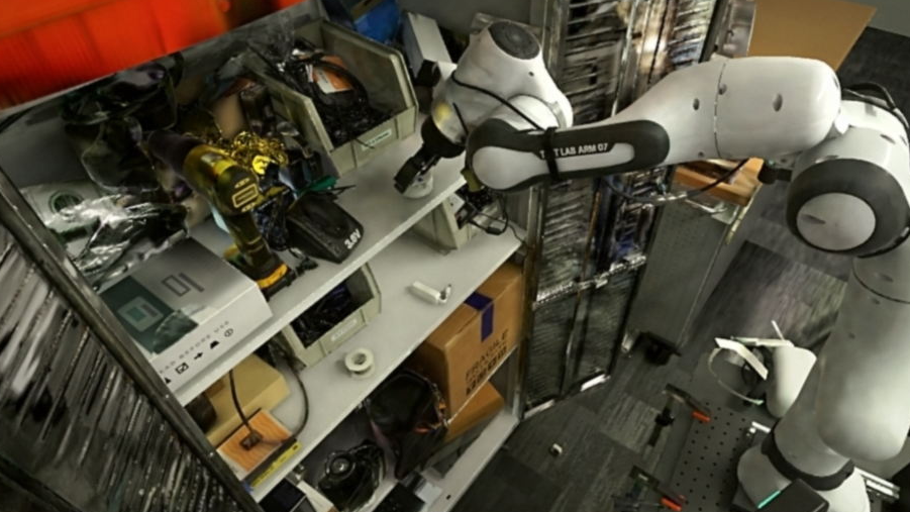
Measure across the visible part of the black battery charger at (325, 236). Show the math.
Real size: about 11.1 cm
Edge pixels: (289, 207), (349, 255)
Size in pixels = sqrt((349 - 289)^2 + (255 - 207)^2) = 77 px
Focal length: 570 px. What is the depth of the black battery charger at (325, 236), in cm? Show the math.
Depth = focal length * real size / size in pixels = 570 * 11.1 / 77 = 82.2 cm
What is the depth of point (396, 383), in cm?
133.1
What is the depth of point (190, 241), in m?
0.768
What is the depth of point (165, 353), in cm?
67.2
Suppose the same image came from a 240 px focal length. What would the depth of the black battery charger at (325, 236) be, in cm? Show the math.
Depth = focal length * real size / size in pixels = 240 * 11.1 / 77 = 34.6 cm
